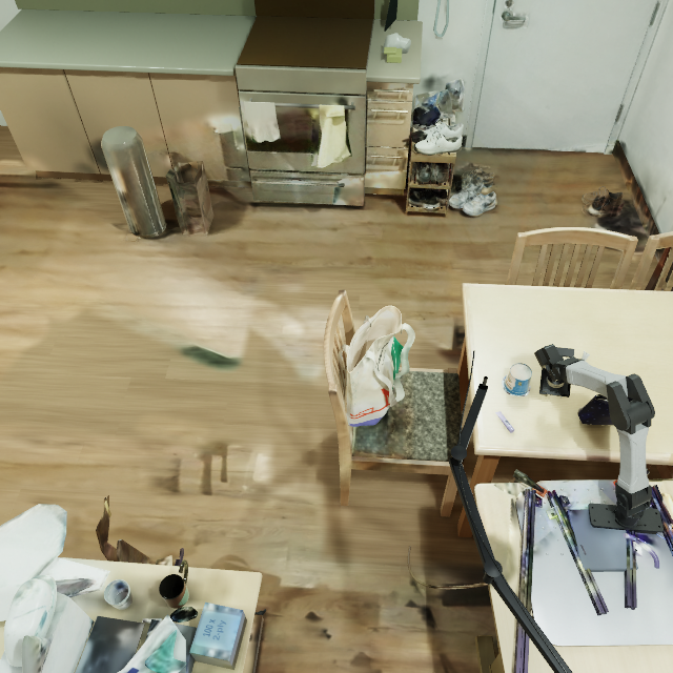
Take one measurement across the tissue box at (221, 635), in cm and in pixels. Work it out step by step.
True size ≈ 14.4 cm
Opposite edges: (196, 629), (241, 641)
Size in the image = sqrt((241 - 196)^2 + (641 - 629)^2) = 47 px
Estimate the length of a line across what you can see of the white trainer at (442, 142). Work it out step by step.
True size ≈ 24.9 cm
Opposite edges: (417, 142), (461, 142)
Size in the image = 461 - 417 = 44 px
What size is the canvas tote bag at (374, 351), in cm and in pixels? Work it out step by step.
True size ≈ 46.3 cm
Opposite edges: (363, 425), (382, 308)
Size in the image = sqrt((382 - 363)^2 + (425 - 308)^2) = 119 px
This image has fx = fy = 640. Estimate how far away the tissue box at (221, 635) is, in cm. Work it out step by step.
Distance from the camera = focal length * true size / size in the image = 640 * 14.4 / 47 = 196.1 cm
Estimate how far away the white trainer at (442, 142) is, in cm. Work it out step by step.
Distance from the camera = focal length * true size / size in the image = 640 * 24.9 / 44 = 362.2 cm
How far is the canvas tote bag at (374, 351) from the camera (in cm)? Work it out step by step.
Distance from the camera = focal length * true size / size in the image = 640 * 46.3 / 119 = 249.0 cm
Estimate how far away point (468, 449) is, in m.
2.899
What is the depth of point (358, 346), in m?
2.419
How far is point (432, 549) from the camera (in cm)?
260.0
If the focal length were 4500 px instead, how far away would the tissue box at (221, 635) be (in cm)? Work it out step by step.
Distance from the camera = focal length * true size / size in the image = 4500 * 14.4 / 47 = 1378.7 cm
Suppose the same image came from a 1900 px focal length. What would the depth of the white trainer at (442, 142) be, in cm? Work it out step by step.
Distance from the camera = focal length * true size / size in the image = 1900 * 24.9 / 44 = 1075.2 cm
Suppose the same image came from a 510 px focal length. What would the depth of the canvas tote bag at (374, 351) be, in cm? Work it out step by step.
Distance from the camera = focal length * true size / size in the image = 510 * 46.3 / 119 = 198.4 cm
